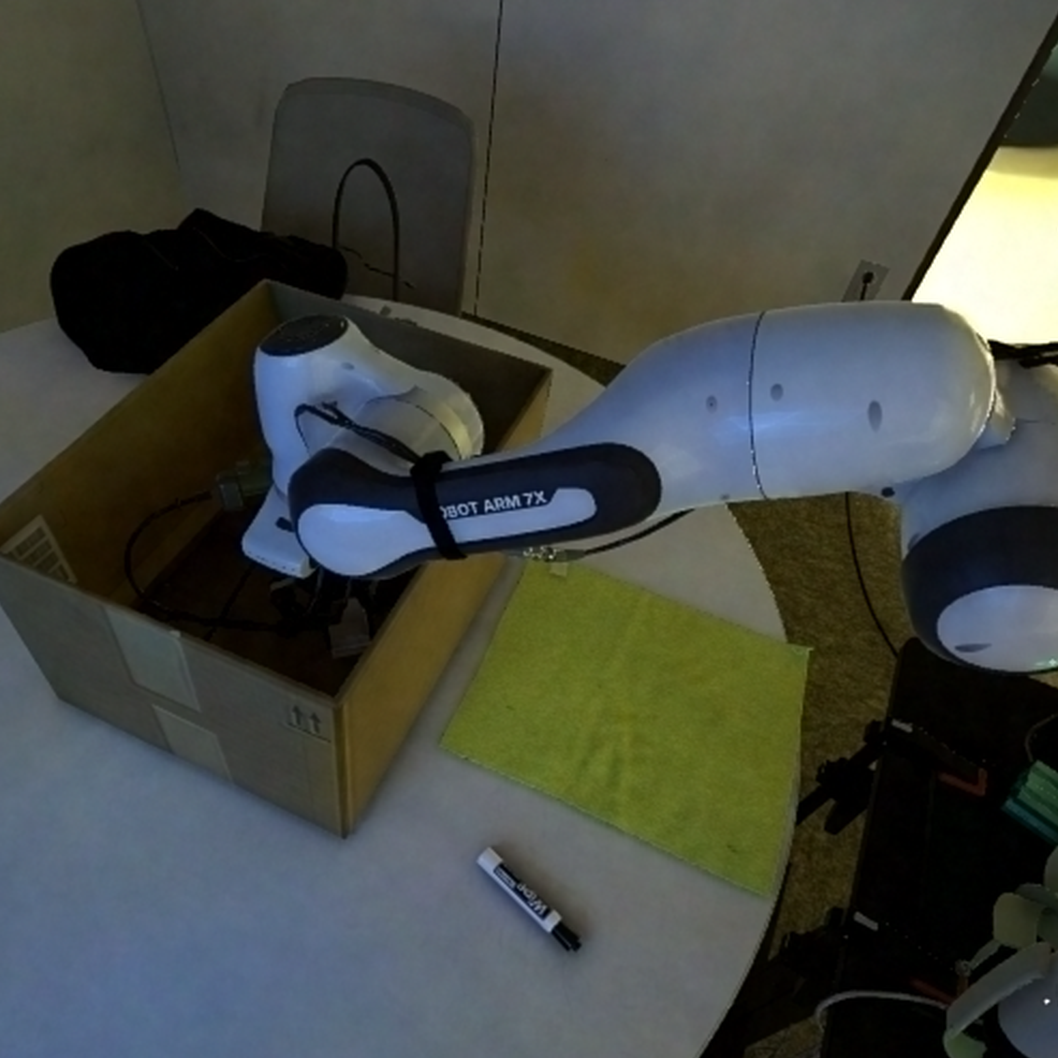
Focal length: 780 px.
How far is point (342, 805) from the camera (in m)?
0.70
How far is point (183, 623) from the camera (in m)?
0.91
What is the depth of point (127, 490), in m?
0.78
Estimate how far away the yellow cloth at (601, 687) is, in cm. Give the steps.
Physical size: about 35.9 cm
Edges: (493, 637), (793, 776)
Apparent size = sqrt((793 - 493)^2 + (776 - 637)^2) = 331 px
Depth = focal length * physical size / apparent size = 780 * 35.9 / 331 = 84.6 cm
